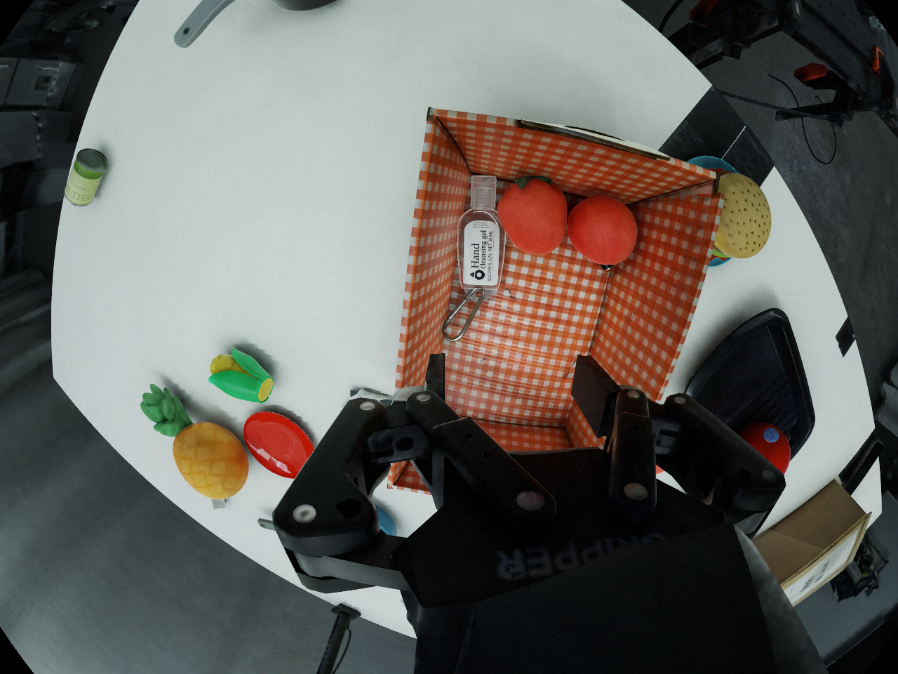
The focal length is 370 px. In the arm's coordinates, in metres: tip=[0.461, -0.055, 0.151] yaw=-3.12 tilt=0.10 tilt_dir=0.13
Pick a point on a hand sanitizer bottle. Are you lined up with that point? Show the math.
Hand sanitizer bottle: pixel (482, 255)
Going straight down, the gripper lands at: (498, 294)
Error right in the image ≈ -0.014 m
Error up in the image ≈ 0.034 m
Image right, in the arm's axes = (cos(yaw), sin(yaw)) = (cos(-3.12), sin(-3.12)) = (-1.000, -0.022)
Image up, in the arm's axes = (-sin(yaw), cos(yaw)) = (0.022, -1.000)
Move = error right × image right + error up × image up = -0.014 × (-1.000, -0.022) + 0.034 × (0.022, -1.000) = (0.015, -0.034) m
New position = tip + move = (0.461, -0.055) + (0.015, -0.034) = (0.476, -0.089) m
Length of the move = √(0.015² + (-0.034)²) = 0.037 m
Lined up (within 0.02 m)? 0.037 ≥ 0.02, so no
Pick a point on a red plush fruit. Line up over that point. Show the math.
Red plush fruit: pixel (592, 234)
Going straight down, the gripper lands at: (498, 294)
Error right in the image ≈ 0.057 m
Error up in the image ≈ 0.060 m
Image right, in the arm's axes = (cos(yaw), sin(yaw)) = (cos(-3.12), sin(-3.12)) = (-1.000, -0.022)
Image up, in the arm's axes = (-sin(yaw), cos(yaw)) = (0.022, -1.000)
Move = error right × image right + error up × image up = 0.057 × (-1.000, -0.022) + 0.060 × (0.022, -1.000) = (-0.056, -0.061) m
New position = tip + move = (0.461, -0.055) + (-0.056, -0.061) = (0.405, -0.116) m
Length of the move = √((-0.056)² + (-0.061)²) = 0.083 m
Lined up already (within 0.02 m)? 0.083 ≥ 0.02, so no
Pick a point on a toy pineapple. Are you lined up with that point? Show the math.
Toy pineapple: pixel (212, 448)
Going straight down, the gripper lands at: (498, 294)
Error right in the image ≈ -0.302 m
Error up in the image ≈ -0.172 m
Image right, in the arm's axes = (cos(yaw), sin(yaw)) = (cos(-3.12), sin(-3.12)) = (-1.000, -0.022)
Image up, in the arm's axes = (-sin(yaw), cos(yaw)) = (0.022, -1.000)
Move = error right × image right + error up × image up = -0.302 × (-1.000, -0.022) + (-0.172) × (0.022, -1.000) = (0.298, 0.179) m
New position = tip + move = (0.461, -0.055) + (0.298, 0.179) = (0.759, 0.124) m
Length of the move = √(0.298² + 0.179²) = 0.348 m
Lined up (within 0.02 m)? 0.348 ≥ 0.02, so no
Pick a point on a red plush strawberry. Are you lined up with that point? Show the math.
Red plush strawberry: pixel (530, 225)
Going straight down, the gripper lands at: (498, 294)
Error right in the image ≈ 0.017 m
Error up in the image ≈ 0.062 m
Image right, in the arm's axes = (cos(yaw), sin(yaw)) = (cos(-3.12), sin(-3.12)) = (-1.000, -0.022)
Image up, in the arm's axes = (-sin(yaw), cos(yaw)) = (0.022, -1.000)
Move = error right × image right + error up × image up = 0.017 × (-1.000, -0.022) + 0.062 × (0.022, -1.000) = (-0.016, -0.062) m
New position = tip + move = (0.461, -0.055) + (-0.016, -0.062) = (0.445, -0.117) m
Length of the move = √((-0.016)² + (-0.062)²) = 0.064 m
Lined up (within 0.02 m)? 0.064 ≥ 0.02, so no
